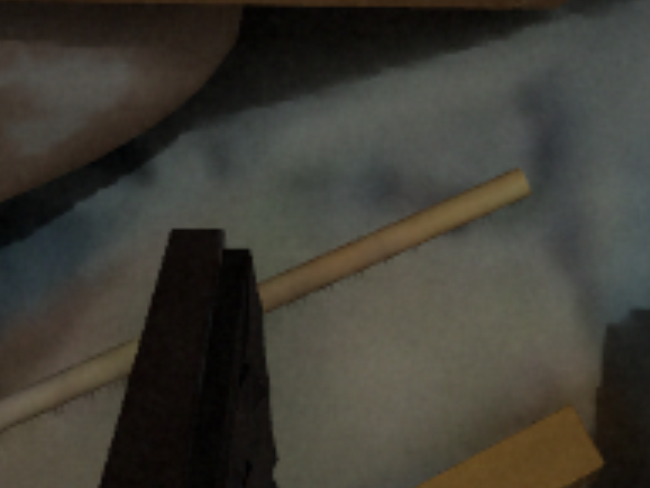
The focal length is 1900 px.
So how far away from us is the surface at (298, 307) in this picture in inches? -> 6.7 in.
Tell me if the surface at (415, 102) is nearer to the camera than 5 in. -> No.
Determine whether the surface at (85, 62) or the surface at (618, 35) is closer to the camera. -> The surface at (85, 62).
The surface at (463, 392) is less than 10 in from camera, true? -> Yes.
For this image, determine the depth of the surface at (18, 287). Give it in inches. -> Roughly 6.8 in from the viewpoint.
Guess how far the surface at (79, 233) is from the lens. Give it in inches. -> Depth: 6.8 in.
